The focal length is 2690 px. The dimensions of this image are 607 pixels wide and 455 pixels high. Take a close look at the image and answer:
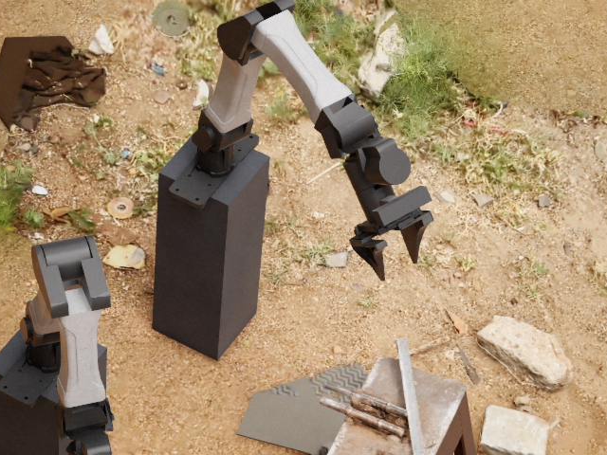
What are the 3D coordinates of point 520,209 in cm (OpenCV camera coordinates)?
(41.5, -3.5, 514.1)

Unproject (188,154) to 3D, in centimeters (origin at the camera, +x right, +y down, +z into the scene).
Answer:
(-19.9, -12.7, 464.8)

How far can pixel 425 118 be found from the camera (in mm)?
5251

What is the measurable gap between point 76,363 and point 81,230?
3.542 ft

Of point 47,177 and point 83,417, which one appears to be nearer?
point 83,417

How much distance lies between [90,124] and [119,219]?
0.239 metres

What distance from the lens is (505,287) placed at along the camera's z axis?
16.492ft

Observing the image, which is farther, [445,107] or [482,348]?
[445,107]

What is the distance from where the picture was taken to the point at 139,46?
5.356 meters

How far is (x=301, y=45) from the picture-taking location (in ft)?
13.887

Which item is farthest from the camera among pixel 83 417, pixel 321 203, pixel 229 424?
pixel 321 203

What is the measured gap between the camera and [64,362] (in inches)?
158.39

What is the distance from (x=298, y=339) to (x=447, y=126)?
0.587 m

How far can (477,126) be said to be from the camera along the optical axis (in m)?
5.237

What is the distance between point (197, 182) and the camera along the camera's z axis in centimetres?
459.9

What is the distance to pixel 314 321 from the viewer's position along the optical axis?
195.35 inches

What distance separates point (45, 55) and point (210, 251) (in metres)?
0.825

